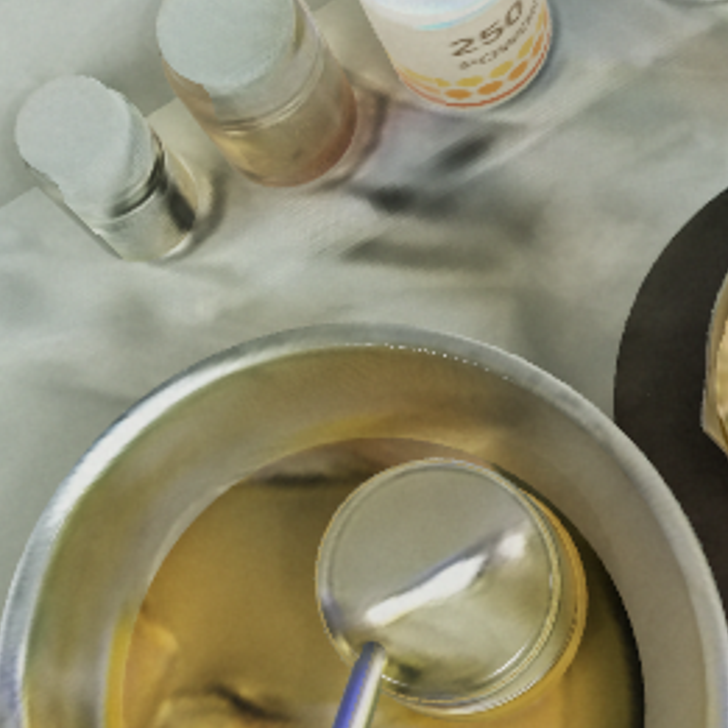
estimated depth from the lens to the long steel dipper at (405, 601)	39.6 inches
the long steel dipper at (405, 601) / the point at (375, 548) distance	1.2 inches
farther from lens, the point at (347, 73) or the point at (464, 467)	the point at (347, 73)
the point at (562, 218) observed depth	45.3 inches
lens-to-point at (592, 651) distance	42.0 inches
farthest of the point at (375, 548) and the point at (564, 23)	the point at (564, 23)
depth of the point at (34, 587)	41.1 inches
